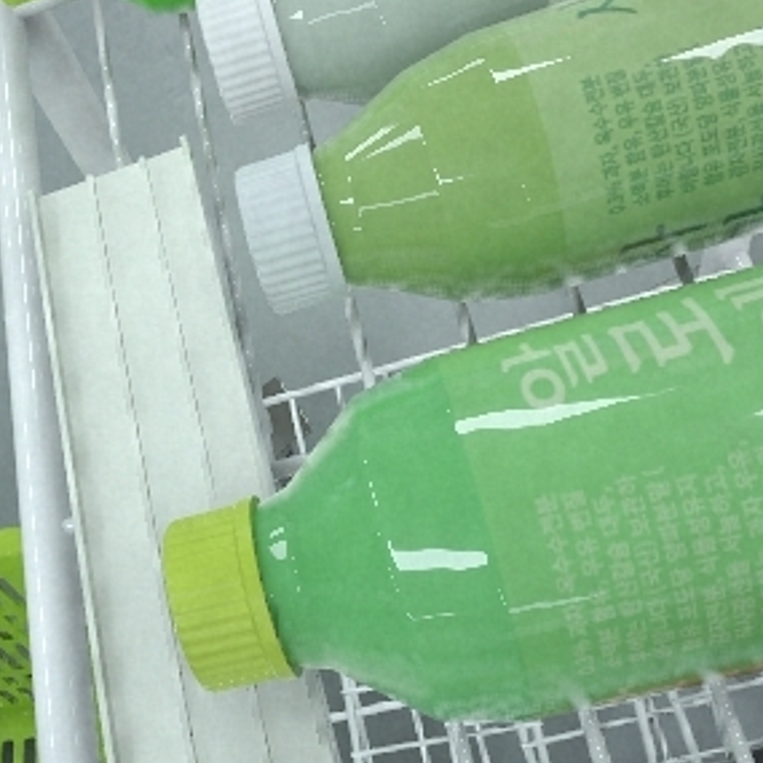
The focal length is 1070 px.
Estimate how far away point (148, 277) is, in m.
0.251
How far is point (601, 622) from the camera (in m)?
0.150
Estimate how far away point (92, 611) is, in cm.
21.6
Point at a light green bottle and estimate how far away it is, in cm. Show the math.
Position in the image: (566, 571)
Endpoints: (568, 318), (651, 695)
Size in the image = sqrt((651 - 568)^2 + (695 - 318)^2) = 386 px
Real size: about 5.8 cm
Depth = focal length * real size / size in the image = 1070 * 5.8 / 386 = 16.1 cm
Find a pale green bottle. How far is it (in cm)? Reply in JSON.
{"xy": [493, 191], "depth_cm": 19.1}
